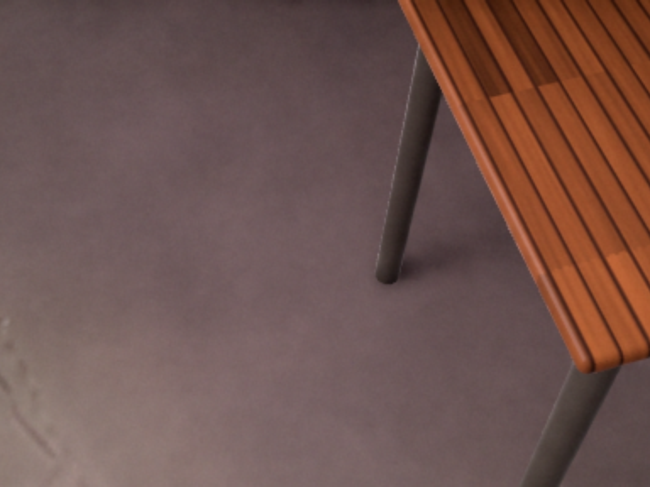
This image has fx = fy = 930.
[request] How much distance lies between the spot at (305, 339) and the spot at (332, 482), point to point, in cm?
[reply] 16.4 centimeters
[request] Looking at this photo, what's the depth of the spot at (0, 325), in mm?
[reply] 1035 millimeters
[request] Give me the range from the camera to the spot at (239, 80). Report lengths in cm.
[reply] 124.1 centimeters
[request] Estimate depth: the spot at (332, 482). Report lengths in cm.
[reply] 92.4 centimeters
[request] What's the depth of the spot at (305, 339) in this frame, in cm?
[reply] 101.6 centimeters
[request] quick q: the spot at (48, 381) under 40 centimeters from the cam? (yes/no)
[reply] No
